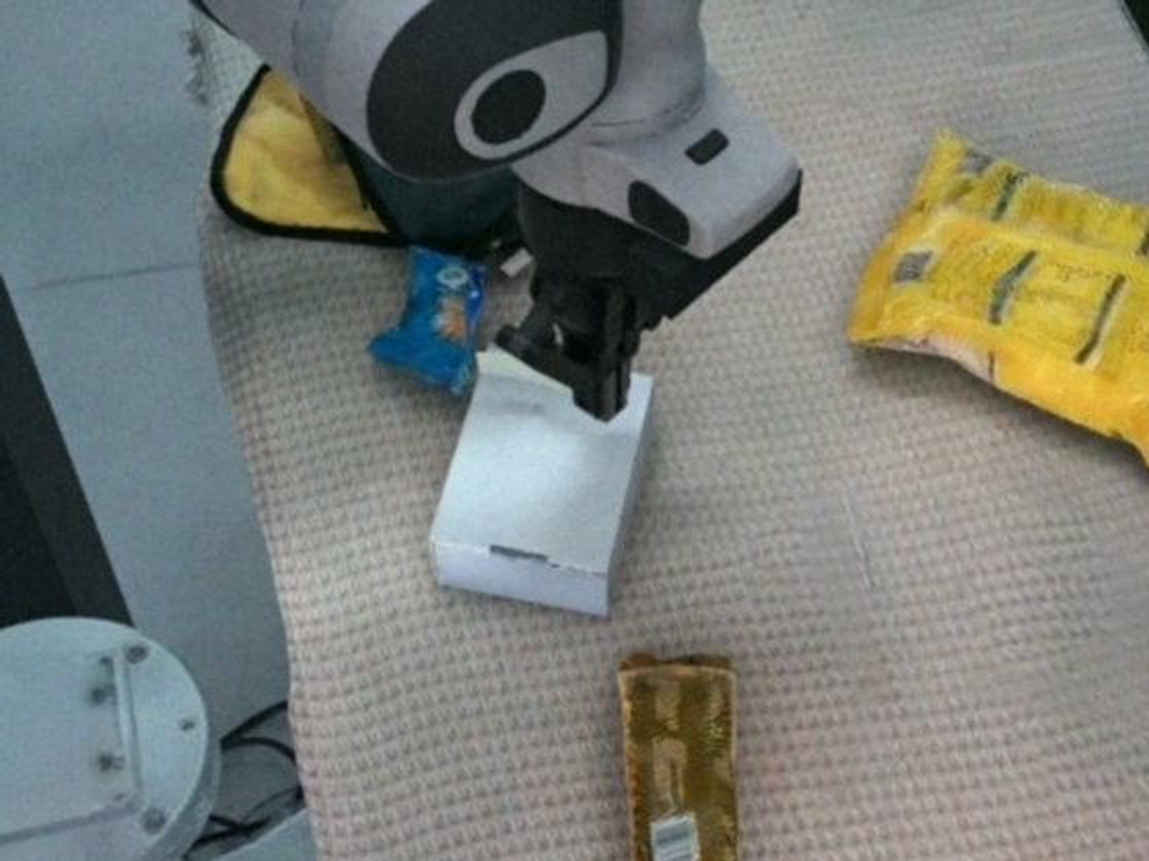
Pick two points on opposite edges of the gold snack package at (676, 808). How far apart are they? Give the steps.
Actual size ≈ 4.8 cm
Edges: (630, 811), (736, 806)
Size in pixels = √((736 − 630)² + (811 − 806)²) = 106 px
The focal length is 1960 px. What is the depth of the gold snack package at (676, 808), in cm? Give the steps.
Depth = focal length × actual size ÷ size in pixels = 1960 × 4.8 ÷ 106 = 88.8 cm
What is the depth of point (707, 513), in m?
1.047
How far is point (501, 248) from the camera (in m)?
1.126
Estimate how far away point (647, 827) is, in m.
0.884
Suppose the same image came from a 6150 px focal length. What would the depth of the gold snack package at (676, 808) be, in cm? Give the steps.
Depth = focal length × actual size ÷ size in pixels = 6150 × 4.8 ÷ 106 = 278.5 cm
